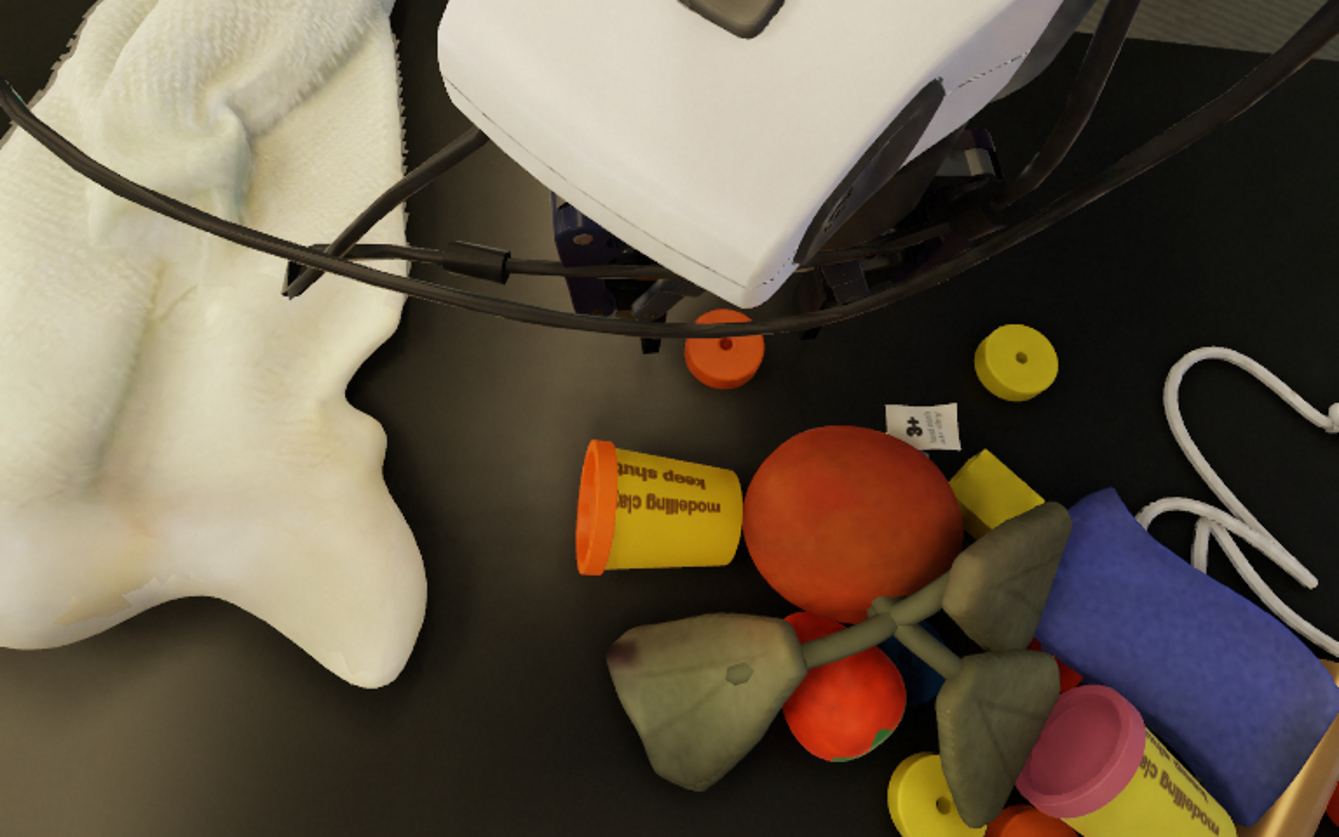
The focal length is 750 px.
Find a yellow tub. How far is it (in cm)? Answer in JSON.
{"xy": [698, 534], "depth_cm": 26.9}
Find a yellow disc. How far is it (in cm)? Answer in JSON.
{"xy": [1027, 353], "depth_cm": 33.5}
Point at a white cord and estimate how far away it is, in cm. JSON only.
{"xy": [1216, 522], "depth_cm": 32.1}
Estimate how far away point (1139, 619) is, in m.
0.288
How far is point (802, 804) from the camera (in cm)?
27.6
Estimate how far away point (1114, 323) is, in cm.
35.8
